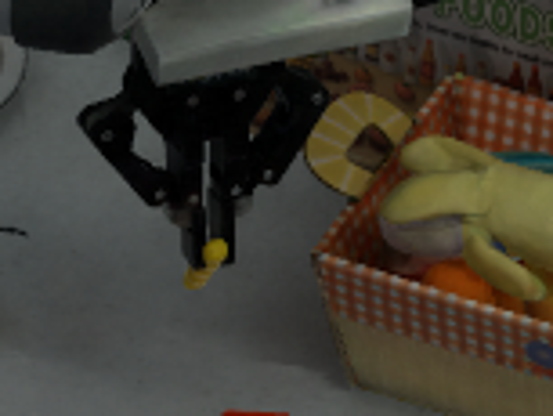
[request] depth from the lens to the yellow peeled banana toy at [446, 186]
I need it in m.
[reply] 2.92 m.
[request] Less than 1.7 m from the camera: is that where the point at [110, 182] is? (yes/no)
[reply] No.
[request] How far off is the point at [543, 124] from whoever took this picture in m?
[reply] 3.04 m.
